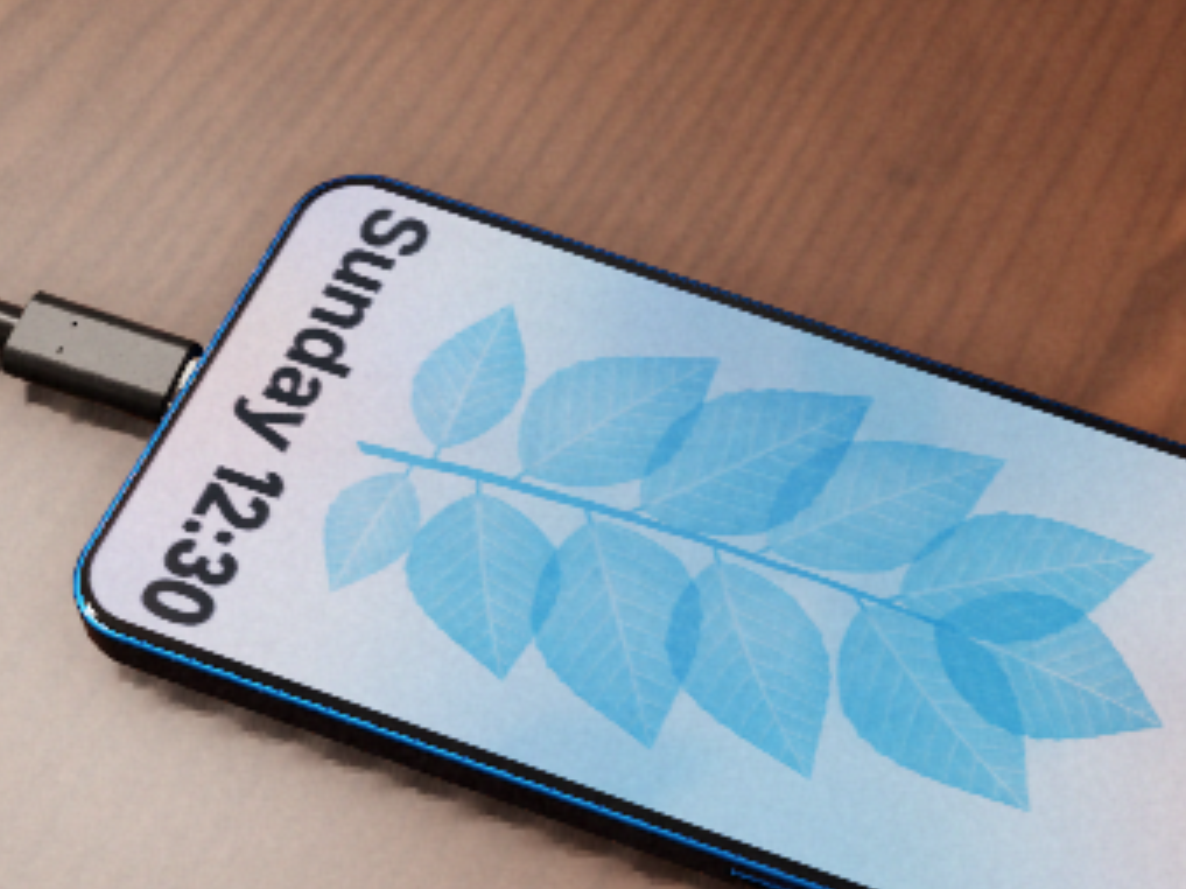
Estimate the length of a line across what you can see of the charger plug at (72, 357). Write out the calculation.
Real size ≈ 1.2 cm
Edges: (62, 391), (90, 306)
Apparent size = √((90 − 62)² + (391 − 306)²) = 89 px
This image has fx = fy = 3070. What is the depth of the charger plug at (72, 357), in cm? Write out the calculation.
Distance = focal length × real size / apparent size = 3070 × 1.2 / 89 = 41.4 cm
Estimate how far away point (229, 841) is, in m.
0.37
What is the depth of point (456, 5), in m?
0.43
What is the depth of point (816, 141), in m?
0.42
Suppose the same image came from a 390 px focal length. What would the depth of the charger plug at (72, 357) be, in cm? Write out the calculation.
Distance = focal length × real size / apparent size = 390 × 1.2 / 89 = 5.3 cm
